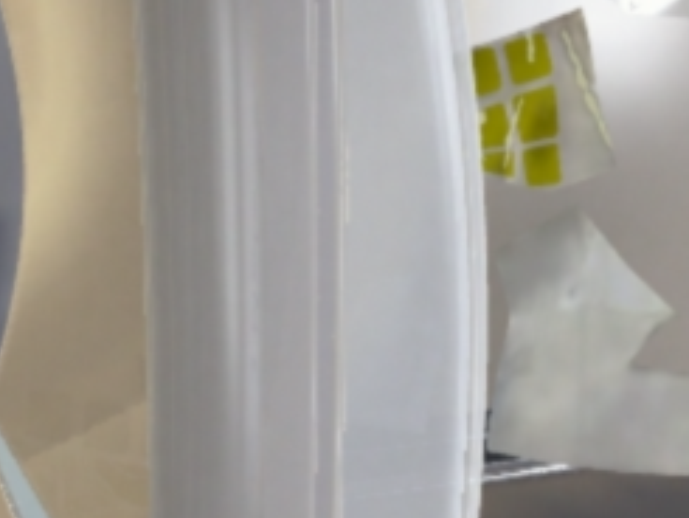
Prompt: Depth estimate for the point at x=541, y=68, please. Give it in meters.
Response: ~0.407 m

Prompt: The point at x=645, y=412 is how far from the camera? Give it in meters.
Response: ~0.449 m

Prompt: Find the distance between the large sheet located at x=541, y=395 and the camera. Give it in meters.
Response: ~0.436 m

Prompt: What's the distance between the point at x=583, y=235 and the large sheet located at x=541, y=395? Give it in meters.
Response: ~0.060 m

Prompt: I want to know how far the point at x=552, y=342 is from the point at x=653, y=415. Give it in meters.
Response: ~0.052 m

Prompt: Find the depth of the point at x=653, y=415. Give it in meters.
Response: ~0.449 m

